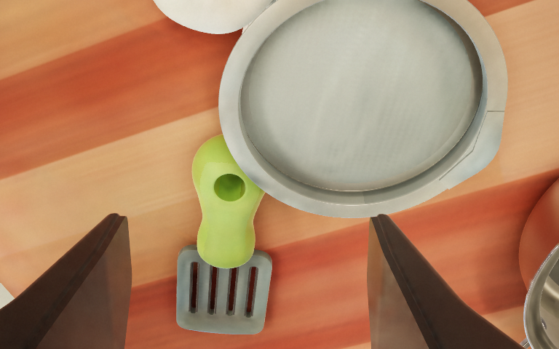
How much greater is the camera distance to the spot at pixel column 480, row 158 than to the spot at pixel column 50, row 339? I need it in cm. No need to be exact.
Behind the spot at pixel column 50, row 339, at a greater camera distance, sits the spot at pixel column 480, row 158, by 9cm.
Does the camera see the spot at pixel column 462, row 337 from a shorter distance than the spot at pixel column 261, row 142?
yes
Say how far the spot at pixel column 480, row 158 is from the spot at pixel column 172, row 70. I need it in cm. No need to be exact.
Measured in 3D, the distance from the spot at pixel column 480, row 158 to the spot at pixel column 172, row 70 is 9cm.
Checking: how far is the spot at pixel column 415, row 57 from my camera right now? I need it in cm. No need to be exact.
The spot at pixel column 415, row 57 appears at a camera distance of 16cm.
